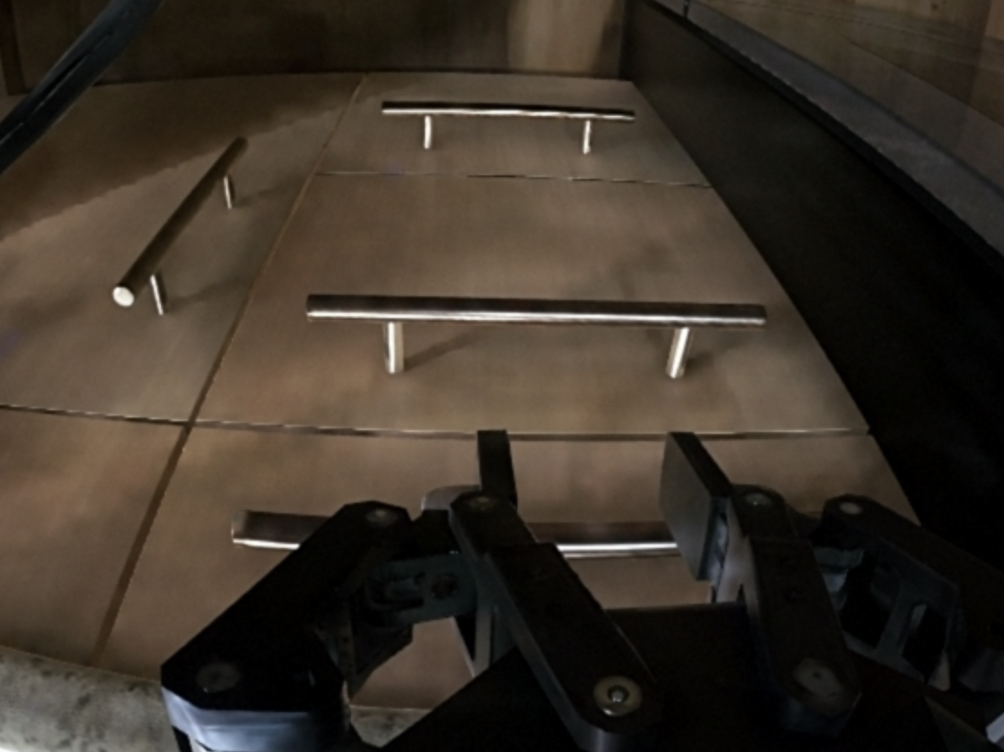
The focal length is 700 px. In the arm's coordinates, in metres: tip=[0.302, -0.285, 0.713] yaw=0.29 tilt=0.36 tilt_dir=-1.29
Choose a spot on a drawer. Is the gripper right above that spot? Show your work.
Drawer: pixel (587, 136)
Spot straight below the gripper: (494, 4)
Gap right in the picture ≈ 0.067 m
Gap up in the picture ≈ -0.055 m
Picture right, in the arm's axes = (cos(yaw), sin(yaw)) = (cos(0.29), sin(0.29)) = (0.958, 0.286)
Picture up, in the arm's axes = (-sin(yaw), cos(yaw)) = (-0.286, 0.958)
Move = gap right × picture right + gap up × picture up = 0.067 × (0.958, 0.286) + (-0.055) × (-0.286, 0.958) = (0.080, -0.034) m
Goal = tip + move = (0.302, -0.285) + (0.080, -0.034) = (0.382, -0.319) m
Distance to move = √(0.080² + (-0.034)²) = 0.087 m
Lined up (within 0.02 m)? 0.087 ≥ 0.02, so no
